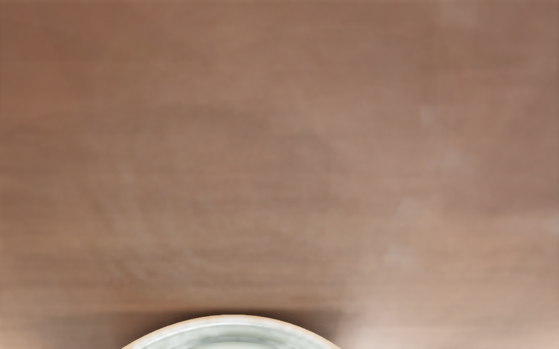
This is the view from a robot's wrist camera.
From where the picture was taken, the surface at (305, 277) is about 78 mm away.
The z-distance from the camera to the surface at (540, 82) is 52 mm.
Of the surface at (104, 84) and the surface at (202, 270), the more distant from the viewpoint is the surface at (202, 270).
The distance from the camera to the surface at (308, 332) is 82 mm.
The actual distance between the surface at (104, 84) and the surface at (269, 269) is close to 36 mm.
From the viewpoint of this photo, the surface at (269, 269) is 76 mm away.
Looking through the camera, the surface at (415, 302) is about 84 mm away.
